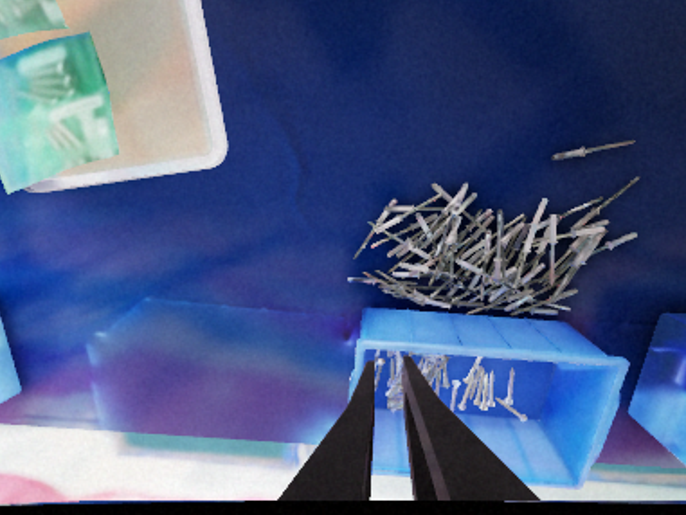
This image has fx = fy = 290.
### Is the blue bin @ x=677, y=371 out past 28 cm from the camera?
nope

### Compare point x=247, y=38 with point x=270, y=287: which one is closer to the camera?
point x=247, y=38

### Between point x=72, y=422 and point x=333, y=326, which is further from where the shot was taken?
point x=72, y=422

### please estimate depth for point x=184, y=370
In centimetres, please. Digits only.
23.3

